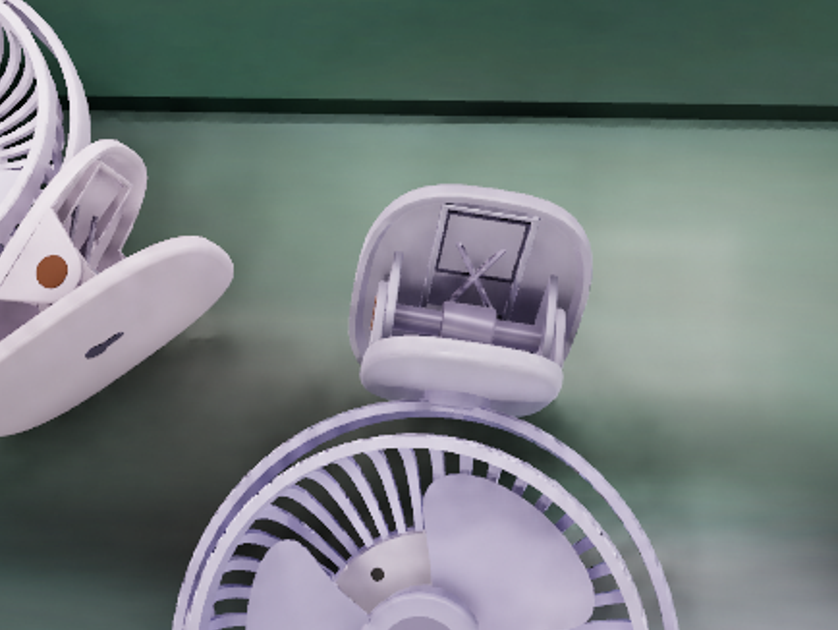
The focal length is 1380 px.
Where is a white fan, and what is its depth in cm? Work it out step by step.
Location: (508, 283)
Edge pixels: (216, 512), (633, 512)
Span in pixels = 633 - 216 = 417 px
Physical span ≈ 12.7 cm
Distance from the camera = focal length · physical span / span in pixels = 1380 · 12.7 / 417 = 42.0 cm
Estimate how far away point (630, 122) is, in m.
0.528
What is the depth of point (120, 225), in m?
0.508
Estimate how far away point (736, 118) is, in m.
0.523
